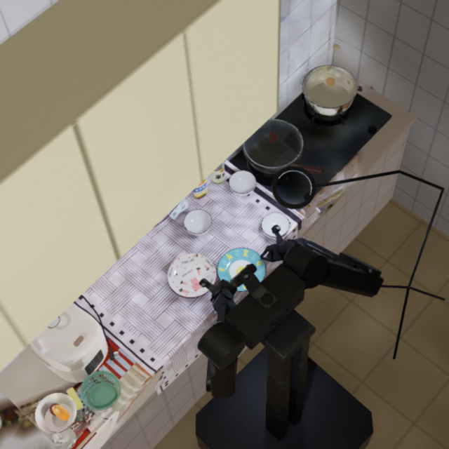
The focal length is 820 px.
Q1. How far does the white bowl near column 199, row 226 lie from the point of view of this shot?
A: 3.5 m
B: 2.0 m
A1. A

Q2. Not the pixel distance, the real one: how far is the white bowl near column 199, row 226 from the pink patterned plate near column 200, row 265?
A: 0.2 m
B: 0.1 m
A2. A

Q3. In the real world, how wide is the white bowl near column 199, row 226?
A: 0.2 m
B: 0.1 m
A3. B

